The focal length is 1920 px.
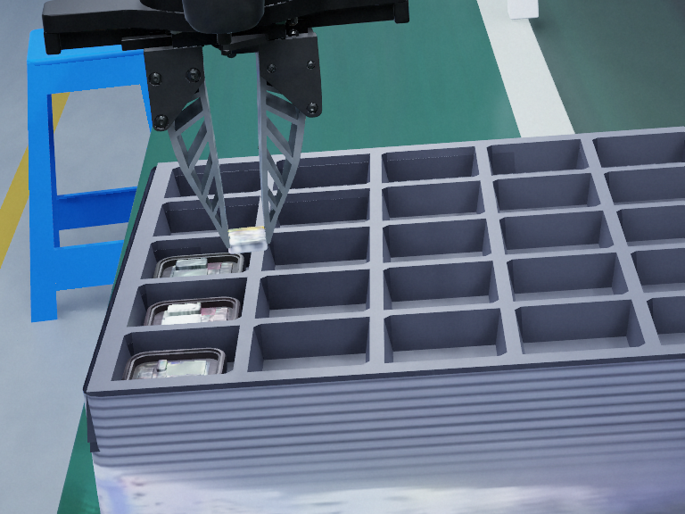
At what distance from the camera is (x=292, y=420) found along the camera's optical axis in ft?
2.576

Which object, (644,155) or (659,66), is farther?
(659,66)

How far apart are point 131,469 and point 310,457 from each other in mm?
74

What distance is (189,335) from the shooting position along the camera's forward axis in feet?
2.748

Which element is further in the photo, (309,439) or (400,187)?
(400,187)

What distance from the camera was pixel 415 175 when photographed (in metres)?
1.038

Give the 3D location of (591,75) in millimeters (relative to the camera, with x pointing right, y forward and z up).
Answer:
(241, 1853, 175)

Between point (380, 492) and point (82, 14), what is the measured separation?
0.231 m

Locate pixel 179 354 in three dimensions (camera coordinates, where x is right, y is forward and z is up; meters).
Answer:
(-0.070, 0.831, -0.042)

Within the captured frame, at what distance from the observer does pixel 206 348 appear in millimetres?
831

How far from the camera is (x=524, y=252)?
0.931 metres

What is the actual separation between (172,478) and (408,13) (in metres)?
0.215

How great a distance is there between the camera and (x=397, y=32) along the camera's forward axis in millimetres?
2011

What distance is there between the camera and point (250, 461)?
2.600ft

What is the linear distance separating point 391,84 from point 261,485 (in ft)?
3.541

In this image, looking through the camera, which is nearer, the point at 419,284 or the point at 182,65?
the point at 182,65

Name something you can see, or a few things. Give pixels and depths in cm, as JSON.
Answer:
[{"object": "battery", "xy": [254, 239], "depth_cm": 78.9}]

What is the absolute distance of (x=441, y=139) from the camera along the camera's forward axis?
1.676 meters
